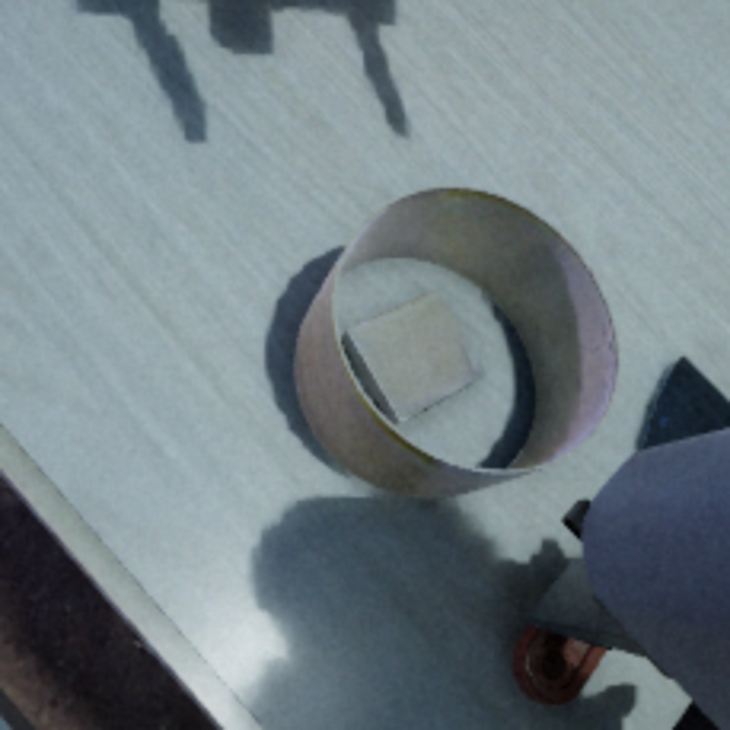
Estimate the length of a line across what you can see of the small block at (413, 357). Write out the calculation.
Physical size ~ 4.4 cm
Edge pixels: (388, 312), (439, 402)
Apparent size = sqrt((439 - 388)**2 + (402 - 312)**2) = 103 px
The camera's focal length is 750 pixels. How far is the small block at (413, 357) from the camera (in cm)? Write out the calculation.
Depth = focal length * physical size / apparent size = 750 * 4.4 / 103 = 32.0 cm
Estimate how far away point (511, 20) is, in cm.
43.8
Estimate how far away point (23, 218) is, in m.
0.30
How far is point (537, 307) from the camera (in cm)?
33.2
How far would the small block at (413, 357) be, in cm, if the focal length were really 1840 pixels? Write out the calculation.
Depth = focal length * physical size / apparent size = 1840 * 4.4 / 103 = 78.6 cm
